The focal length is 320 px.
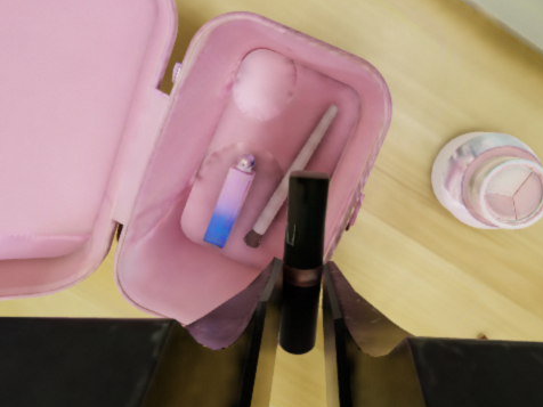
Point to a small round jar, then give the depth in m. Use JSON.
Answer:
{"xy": [500, 185], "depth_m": 0.197}

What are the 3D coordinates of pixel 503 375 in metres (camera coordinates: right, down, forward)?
(0.022, 0.016, 0.031)

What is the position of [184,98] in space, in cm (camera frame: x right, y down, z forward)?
(-5.0, -6.4, 19.3)

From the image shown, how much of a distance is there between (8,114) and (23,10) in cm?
5.3

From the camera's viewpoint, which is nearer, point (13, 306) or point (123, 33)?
point (123, 33)

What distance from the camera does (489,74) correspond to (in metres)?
0.234

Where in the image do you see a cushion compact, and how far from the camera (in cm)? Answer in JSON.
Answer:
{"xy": [440, 164], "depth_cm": 24.2}

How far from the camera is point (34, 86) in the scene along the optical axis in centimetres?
18.0

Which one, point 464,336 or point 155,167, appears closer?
point 155,167

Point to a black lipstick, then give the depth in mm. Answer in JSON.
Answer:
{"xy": [309, 190], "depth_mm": 127}

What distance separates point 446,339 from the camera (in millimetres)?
34

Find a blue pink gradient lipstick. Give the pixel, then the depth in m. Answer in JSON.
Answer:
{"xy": [218, 234], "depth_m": 0.283}

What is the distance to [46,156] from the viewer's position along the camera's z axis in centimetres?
20.0

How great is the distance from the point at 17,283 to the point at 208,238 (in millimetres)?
119

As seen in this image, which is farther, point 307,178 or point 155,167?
point 155,167

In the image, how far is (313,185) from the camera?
12.6 centimetres

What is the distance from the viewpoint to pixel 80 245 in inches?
9.39

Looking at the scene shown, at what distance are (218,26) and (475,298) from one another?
308 millimetres

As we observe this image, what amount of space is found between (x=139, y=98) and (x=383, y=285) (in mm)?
251

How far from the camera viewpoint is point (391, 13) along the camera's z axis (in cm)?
23.3

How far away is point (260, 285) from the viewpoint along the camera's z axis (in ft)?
0.369

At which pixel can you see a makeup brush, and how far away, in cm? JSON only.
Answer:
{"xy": [305, 156], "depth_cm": 26.2}
